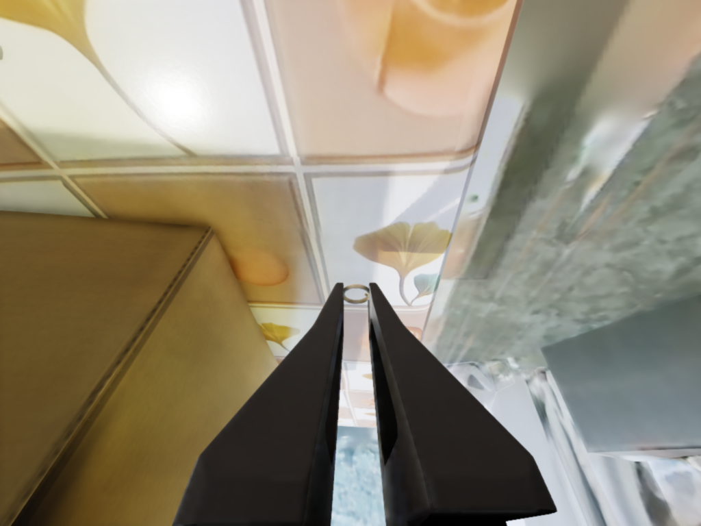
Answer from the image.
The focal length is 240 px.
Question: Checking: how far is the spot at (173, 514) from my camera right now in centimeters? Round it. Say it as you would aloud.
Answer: Eleven centimetres

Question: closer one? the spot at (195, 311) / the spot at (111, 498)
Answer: The spot at (111, 498)

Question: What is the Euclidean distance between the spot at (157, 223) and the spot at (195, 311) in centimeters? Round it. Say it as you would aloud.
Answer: Five centimetres

